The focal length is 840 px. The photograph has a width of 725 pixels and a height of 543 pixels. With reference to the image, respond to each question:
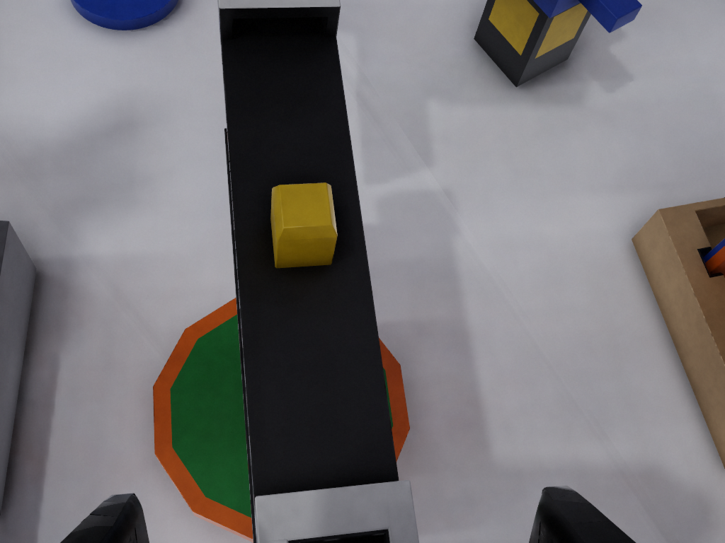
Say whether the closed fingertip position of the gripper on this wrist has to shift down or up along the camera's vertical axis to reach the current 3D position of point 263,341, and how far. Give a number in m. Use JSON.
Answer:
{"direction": "up", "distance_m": 0.025}

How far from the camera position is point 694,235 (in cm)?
37.0

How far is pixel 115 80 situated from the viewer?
0.407 meters

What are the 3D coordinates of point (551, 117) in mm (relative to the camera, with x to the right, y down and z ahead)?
(95, -78, 427)

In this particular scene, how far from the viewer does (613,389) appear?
0.369m

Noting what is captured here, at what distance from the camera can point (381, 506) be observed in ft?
0.485

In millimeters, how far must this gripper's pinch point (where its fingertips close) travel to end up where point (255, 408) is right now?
51

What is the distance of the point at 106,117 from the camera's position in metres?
0.398

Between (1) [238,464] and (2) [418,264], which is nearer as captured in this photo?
(1) [238,464]

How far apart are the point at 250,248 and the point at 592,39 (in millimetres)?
332

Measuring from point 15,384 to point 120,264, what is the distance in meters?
0.067

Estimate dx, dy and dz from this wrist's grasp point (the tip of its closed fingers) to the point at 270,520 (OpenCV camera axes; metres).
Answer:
(-0.013, 0.004, 0.028)

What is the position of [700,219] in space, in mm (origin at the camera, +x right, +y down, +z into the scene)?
(155, -24, 388)

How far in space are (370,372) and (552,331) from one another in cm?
22.4

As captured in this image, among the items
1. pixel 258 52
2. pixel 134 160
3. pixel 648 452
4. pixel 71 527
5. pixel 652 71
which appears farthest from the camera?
pixel 652 71

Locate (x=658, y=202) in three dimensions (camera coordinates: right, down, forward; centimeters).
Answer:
(14.4, -3.4, 41.2)

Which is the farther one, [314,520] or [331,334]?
[331,334]

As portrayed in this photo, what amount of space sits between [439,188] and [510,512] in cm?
15.2

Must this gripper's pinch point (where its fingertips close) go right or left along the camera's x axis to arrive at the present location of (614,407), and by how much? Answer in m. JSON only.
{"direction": "right", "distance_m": 0.112}

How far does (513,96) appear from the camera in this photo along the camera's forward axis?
0.429 m

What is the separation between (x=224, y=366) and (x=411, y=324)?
9.8cm

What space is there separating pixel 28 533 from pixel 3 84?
8.21 inches

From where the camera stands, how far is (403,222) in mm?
392

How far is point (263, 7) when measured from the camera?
0.191m

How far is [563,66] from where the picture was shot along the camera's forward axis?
0.441 meters

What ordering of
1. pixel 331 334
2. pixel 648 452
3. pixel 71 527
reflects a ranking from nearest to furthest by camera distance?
pixel 331 334, pixel 71 527, pixel 648 452

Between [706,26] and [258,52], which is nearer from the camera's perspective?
[258,52]
